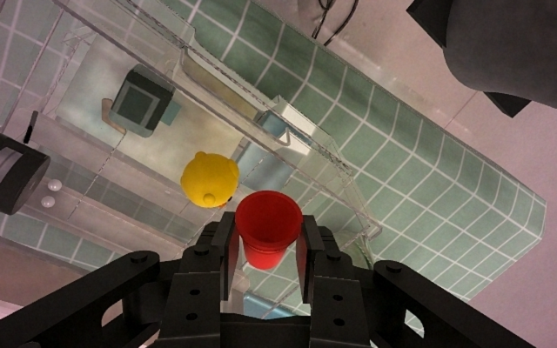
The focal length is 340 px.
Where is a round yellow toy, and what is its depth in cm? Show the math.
Location: (212, 177)
Edges: (183, 169), (235, 190)
Span in the image = √((235 − 183)² + (190 − 169)²) = 56 px
Real span ≈ 3.3 cm
Distance = focal length × real span / span in the image = 340 × 3.3 / 56 = 20.0 cm
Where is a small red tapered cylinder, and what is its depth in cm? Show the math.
Location: (279, 221)
Edges: (260, 191), (281, 258)
Span in the image = √((281 − 260)² + (258 − 191)²) = 70 px
Real span ≈ 3.2 cm
Distance = focal length × real span / span in the image = 340 × 3.2 / 70 = 15.5 cm
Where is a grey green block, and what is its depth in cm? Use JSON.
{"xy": [140, 109], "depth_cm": 17.4}
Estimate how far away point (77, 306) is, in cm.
8.2
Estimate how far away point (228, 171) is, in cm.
20.0
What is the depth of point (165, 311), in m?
0.074
